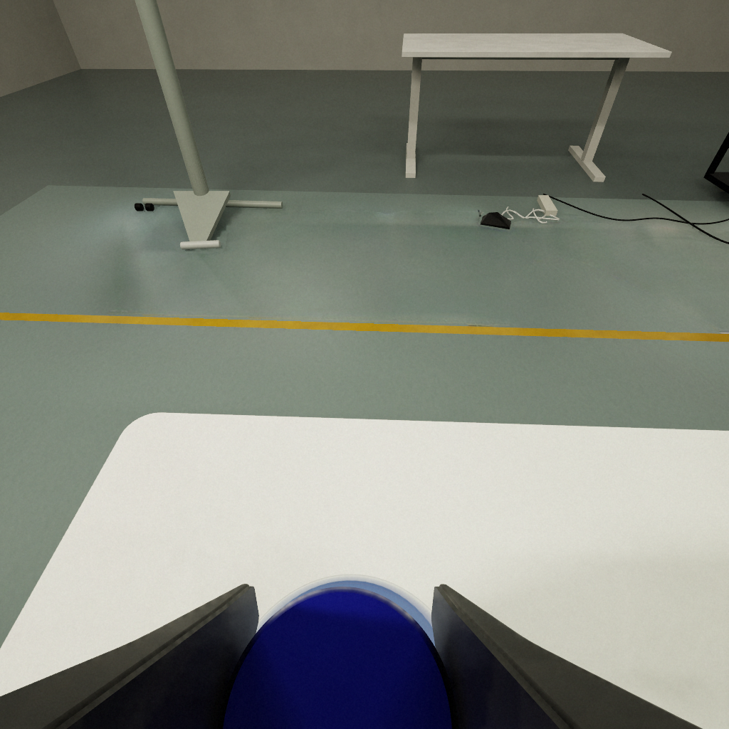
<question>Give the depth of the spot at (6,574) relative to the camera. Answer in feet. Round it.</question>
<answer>3 feet.</answer>
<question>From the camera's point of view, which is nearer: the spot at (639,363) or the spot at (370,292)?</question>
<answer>The spot at (639,363).</answer>
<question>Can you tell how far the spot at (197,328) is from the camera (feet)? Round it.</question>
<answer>6 feet.</answer>
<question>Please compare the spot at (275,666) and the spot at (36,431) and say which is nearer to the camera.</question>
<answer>The spot at (275,666).</answer>
